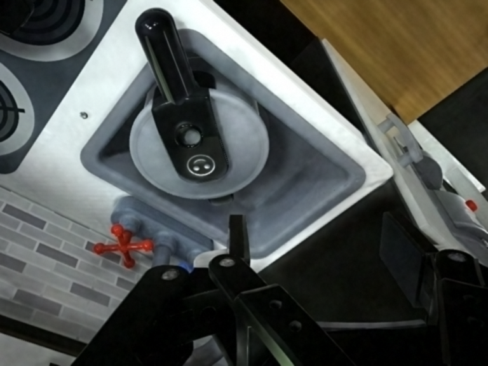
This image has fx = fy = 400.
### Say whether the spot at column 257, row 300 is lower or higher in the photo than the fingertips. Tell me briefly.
In the photo, the spot at column 257, row 300 appears lower than the fingertips.

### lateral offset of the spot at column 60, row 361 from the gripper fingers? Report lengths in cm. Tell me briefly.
13.4 centimeters left.

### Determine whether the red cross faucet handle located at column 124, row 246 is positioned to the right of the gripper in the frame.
No

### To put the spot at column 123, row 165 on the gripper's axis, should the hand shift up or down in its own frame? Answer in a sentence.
The gripper should go down.

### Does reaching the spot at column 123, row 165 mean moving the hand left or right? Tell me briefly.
Easy: left.

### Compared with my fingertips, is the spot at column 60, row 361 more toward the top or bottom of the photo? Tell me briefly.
The spot at column 60, row 361 is nearer the bottom of the photo than the fingertips.

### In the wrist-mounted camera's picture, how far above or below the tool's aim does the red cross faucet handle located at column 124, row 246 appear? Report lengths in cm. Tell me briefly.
11.2 centimeters down.

